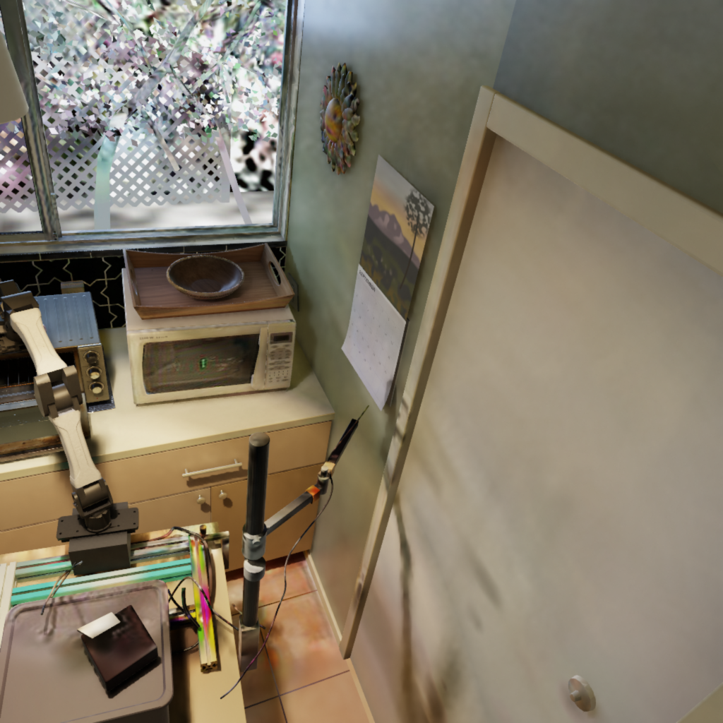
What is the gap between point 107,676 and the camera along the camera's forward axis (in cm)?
119.8

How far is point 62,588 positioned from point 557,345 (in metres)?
1.385

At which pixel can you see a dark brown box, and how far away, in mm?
[125,650], 1244 mm

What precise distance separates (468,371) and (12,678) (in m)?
1.147

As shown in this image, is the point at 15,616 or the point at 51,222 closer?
the point at 15,616

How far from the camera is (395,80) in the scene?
4.517ft

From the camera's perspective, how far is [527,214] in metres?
1.044

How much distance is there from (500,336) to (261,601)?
5.937 feet

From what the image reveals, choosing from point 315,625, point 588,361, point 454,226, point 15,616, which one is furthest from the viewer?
point 315,625

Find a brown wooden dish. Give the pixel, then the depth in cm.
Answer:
(219, 275), 203.9 cm

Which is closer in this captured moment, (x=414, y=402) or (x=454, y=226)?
(x=454, y=226)

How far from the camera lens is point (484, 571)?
1332 millimetres

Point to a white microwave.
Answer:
(181, 361)

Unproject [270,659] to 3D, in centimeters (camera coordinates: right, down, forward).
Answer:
(-35.4, 115.3, 228.3)

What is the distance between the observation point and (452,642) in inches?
59.76

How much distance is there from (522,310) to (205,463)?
127.6 cm

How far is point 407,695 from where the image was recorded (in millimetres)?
1847

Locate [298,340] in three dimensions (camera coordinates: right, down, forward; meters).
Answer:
(-0.253, -0.083, 2.357)

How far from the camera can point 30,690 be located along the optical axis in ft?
3.949

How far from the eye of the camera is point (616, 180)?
2.710 feet
